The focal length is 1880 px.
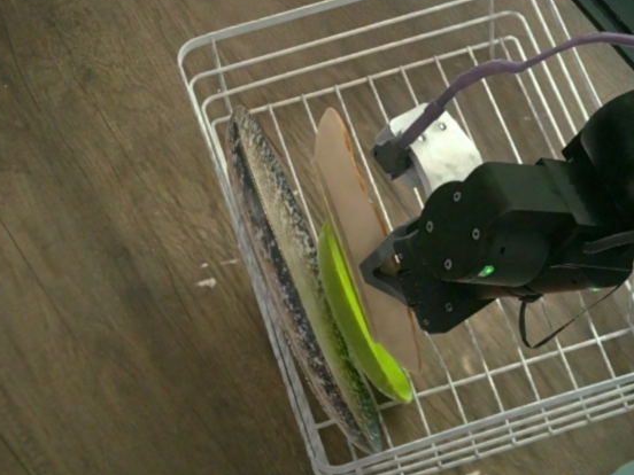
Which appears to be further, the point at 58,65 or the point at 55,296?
the point at 58,65

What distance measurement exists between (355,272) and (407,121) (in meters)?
0.134

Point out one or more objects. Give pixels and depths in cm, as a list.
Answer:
- large speckled beige plate (269, 239): 123.0 cm
- white wire dish rack (332, 2): 153.3 cm

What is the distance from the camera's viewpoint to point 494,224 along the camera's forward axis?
1.028 metres

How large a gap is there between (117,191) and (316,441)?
30.3 centimetres

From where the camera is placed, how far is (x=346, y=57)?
1.580m

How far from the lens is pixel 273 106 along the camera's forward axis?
159.5cm

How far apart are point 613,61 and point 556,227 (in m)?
0.601

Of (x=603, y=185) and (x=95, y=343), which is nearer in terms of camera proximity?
(x=603, y=185)

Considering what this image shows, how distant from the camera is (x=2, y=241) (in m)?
1.572

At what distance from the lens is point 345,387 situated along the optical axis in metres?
1.422

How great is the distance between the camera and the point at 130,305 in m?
1.532

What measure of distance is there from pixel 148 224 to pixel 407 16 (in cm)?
27.7

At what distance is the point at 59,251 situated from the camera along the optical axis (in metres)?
1.564

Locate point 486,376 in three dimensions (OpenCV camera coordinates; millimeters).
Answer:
(131, 108, 1450)

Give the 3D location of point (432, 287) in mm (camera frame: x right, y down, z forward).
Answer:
(71, 31, 1150)

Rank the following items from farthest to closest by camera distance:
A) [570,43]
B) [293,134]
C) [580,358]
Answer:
[293,134], [580,358], [570,43]

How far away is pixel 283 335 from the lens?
1.479 m
